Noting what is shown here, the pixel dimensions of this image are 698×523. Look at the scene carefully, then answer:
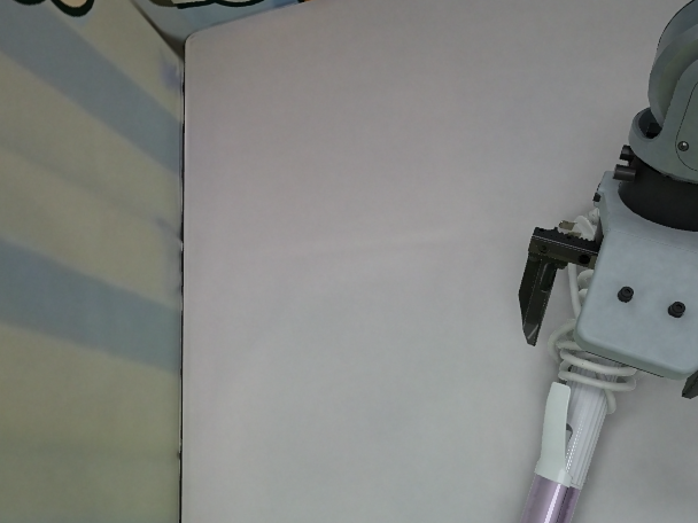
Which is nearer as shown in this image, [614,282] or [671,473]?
[614,282]

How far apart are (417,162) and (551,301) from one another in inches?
6.21

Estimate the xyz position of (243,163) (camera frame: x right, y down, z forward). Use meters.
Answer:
(-0.096, -0.090, 0.614)

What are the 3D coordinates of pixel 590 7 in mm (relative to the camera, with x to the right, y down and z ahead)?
(197, -208, 561)

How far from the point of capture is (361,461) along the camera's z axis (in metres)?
0.507

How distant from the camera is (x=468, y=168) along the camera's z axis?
1.807 feet

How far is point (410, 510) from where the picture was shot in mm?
488

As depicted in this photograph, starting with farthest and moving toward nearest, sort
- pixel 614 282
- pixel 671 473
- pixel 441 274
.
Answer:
pixel 441 274, pixel 671 473, pixel 614 282

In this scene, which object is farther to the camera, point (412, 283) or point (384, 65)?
point (384, 65)

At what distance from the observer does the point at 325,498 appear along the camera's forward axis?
0.507 m

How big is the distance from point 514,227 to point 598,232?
0.595 feet

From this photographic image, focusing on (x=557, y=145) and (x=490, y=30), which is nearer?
(x=557, y=145)

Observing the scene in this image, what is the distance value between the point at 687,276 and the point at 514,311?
0.223 meters

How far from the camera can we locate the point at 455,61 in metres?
0.582

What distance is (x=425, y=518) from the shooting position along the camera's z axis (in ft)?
1.586

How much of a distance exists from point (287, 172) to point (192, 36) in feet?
0.647

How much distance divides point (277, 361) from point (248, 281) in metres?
0.076

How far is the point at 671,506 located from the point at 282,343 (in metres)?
0.298

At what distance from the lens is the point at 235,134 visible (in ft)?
2.052

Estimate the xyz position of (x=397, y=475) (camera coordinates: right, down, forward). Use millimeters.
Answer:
(36, 157, 497)

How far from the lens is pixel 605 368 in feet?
1.387

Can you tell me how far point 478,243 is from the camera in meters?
0.531

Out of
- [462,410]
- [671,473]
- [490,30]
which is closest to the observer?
[671,473]
